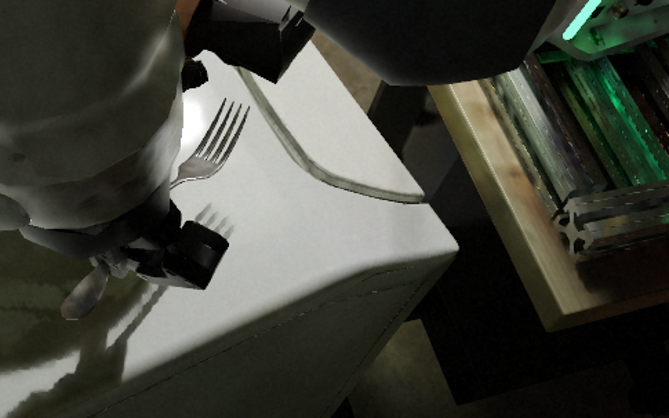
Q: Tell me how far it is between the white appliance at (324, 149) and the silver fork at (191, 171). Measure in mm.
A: 154 millimeters
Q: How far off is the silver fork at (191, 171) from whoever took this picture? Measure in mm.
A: 499 millimeters
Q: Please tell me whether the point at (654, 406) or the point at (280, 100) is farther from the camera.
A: the point at (654, 406)
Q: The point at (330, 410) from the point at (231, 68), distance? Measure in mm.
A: 530 millimeters
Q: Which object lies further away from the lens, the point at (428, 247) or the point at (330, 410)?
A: the point at (330, 410)
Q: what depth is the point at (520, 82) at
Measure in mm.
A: 690 millimeters
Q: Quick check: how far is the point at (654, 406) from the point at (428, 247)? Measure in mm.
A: 1059 millimeters
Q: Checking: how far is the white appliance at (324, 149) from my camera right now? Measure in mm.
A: 627 millimeters
